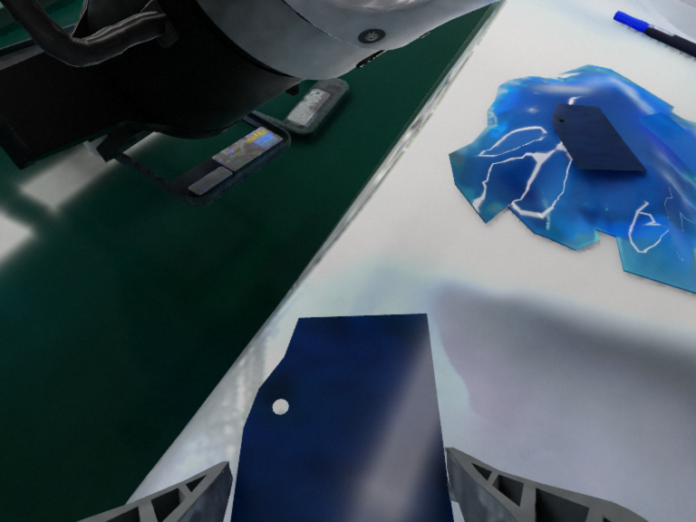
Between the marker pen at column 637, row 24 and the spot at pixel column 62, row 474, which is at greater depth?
The marker pen at column 637, row 24 lies farther out.
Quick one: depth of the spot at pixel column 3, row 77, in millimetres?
About 165 mm from the camera.
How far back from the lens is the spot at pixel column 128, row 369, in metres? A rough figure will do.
I'd say 0.25 m.
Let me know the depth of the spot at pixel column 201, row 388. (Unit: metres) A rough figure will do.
Approximately 0.25 m.
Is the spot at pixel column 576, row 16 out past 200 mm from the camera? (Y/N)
Y
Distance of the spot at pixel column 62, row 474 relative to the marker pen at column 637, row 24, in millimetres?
That's roughly 563 mm.
